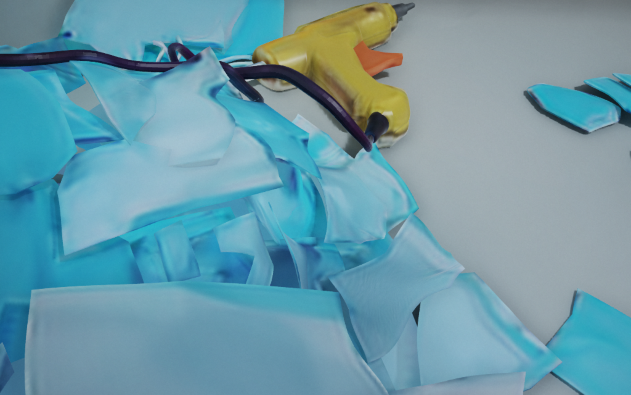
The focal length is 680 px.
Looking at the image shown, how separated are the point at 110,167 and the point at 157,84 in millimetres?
69

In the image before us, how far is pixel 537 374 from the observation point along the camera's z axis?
0.788 ft

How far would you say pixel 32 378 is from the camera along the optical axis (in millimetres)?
151

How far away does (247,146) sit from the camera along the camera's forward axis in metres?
0.223

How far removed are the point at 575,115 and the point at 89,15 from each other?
0.290 m

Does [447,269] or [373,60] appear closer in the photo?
[447,269]

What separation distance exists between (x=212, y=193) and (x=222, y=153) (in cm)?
1.3

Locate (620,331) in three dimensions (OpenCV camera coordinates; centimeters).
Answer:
(11.8, 5.2, 26.4)

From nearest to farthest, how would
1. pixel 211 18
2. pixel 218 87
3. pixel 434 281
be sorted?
pixel 434 281 → pixel 218 87 → pixel 211 18

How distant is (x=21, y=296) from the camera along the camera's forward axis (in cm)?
18.0

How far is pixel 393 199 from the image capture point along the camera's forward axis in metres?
0.312

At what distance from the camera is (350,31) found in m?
0.417

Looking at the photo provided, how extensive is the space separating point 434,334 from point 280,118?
0.386ft

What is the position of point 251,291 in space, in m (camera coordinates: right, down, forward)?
(-0.017, 0.025, 0.182)

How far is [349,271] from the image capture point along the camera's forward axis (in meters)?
0.243

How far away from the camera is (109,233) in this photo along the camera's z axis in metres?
0.188

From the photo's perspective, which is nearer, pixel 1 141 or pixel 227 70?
pixel 1 141

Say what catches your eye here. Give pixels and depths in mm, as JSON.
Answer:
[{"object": "black glue gun cord", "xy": [265, 72], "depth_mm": 293}, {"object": "flat blue scrap", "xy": [600, 113], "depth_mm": 374}, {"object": "blue offcut", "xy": [411, 257], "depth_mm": 247}]
